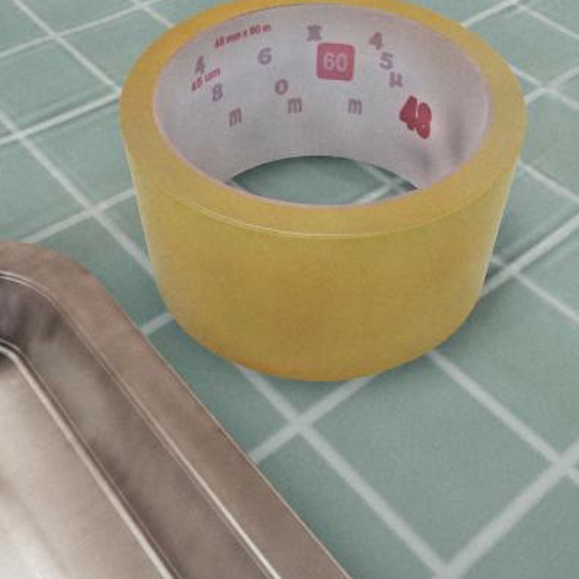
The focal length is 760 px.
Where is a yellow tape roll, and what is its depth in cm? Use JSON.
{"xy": [351, 313], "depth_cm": 16.9}
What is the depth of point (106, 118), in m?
0.258
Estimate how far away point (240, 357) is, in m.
0.189
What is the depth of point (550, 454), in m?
0.176
